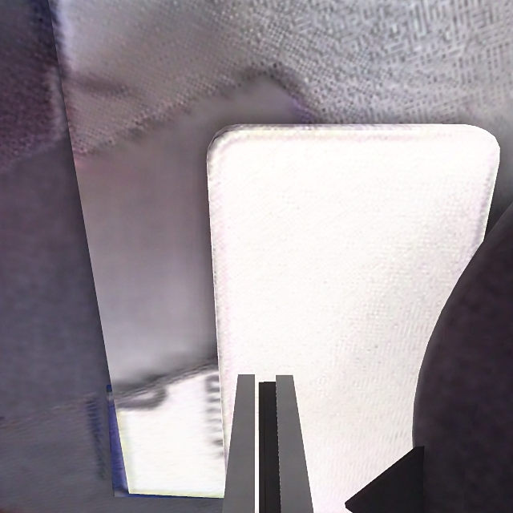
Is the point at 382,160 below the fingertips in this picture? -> No
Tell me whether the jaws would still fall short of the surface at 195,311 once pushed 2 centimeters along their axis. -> Yes
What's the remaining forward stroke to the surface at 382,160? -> About 3.8 centimeters
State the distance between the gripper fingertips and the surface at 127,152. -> About 7.5 centimeters
